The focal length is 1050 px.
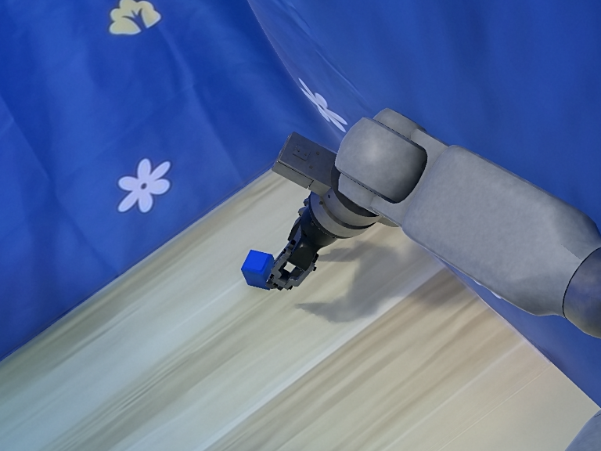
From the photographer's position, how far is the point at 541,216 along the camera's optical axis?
0.860 m

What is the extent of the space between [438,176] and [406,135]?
0.069 m

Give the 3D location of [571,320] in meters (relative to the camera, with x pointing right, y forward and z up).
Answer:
(0.220, 0.847, -0.077)

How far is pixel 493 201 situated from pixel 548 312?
10.4 centimetres

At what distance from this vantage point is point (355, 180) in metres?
0.986

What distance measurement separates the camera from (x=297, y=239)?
116.7 cm

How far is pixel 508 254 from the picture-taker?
868 millimetres

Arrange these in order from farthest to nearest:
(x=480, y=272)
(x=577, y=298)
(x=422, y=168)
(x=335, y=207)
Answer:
(x=335, y=207), (x=422, y=168), (x=480, y=272), (x=577, y=298)

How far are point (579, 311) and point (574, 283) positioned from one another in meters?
0.022

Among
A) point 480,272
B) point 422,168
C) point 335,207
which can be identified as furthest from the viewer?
point 335,207

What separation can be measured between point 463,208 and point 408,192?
9.0cm

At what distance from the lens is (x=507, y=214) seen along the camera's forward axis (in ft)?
2.883

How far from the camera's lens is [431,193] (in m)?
0.931

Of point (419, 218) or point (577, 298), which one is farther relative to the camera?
point (419, 218)

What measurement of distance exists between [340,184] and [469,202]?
0.497 ft

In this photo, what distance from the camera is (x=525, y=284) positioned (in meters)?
0.856

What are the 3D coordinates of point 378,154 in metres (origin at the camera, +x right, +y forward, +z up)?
(0.072, 0.972, 0.066)

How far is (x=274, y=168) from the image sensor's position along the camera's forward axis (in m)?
1.058

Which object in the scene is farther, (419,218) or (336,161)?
(336,161)

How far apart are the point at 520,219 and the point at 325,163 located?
251 mm

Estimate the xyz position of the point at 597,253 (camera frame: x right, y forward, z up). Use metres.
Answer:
(0.237, 0.833, -0.022)

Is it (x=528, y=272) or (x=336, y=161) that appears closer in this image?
(x=528, y=272)

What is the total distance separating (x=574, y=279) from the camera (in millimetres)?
830
